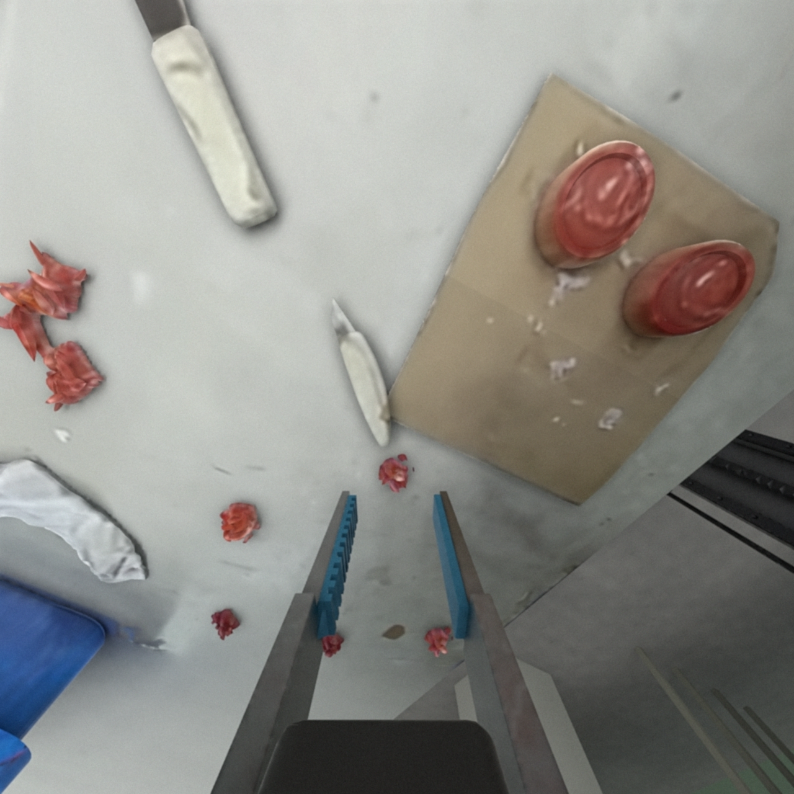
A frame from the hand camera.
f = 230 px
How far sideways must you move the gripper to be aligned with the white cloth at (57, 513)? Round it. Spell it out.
Twenty-one centimetres left
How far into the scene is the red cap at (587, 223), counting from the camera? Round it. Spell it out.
Ten centimetres
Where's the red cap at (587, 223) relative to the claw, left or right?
Right
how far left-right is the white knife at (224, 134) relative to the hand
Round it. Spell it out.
Seven centimetres left
